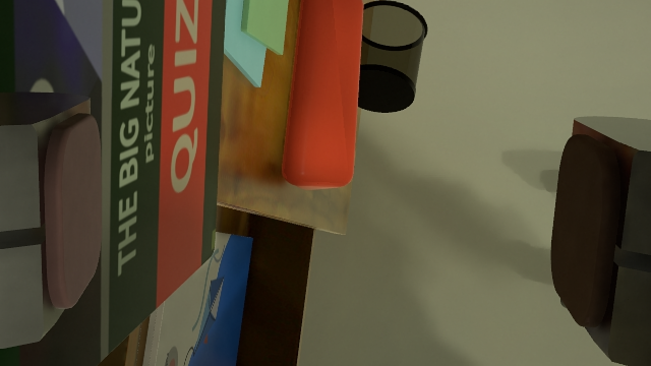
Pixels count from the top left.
<question>Would you say point <315, 182> lies more than 40 cm from where the camera is? Write 1 for yes and 0 for no.</question>
<answer>1</answer>
<question>What's the as-the-crow-flies distance from the red glasses case at <329, 56> to the notebook at <153, 324>?</question>
<answer>28.6 cm</answer>
<question>I need to know: is point <272, 227> nearer the camera than the notebook at <153, 324> is? Write 1 for yes and 0 for no.</question>
<answer>0</answer>
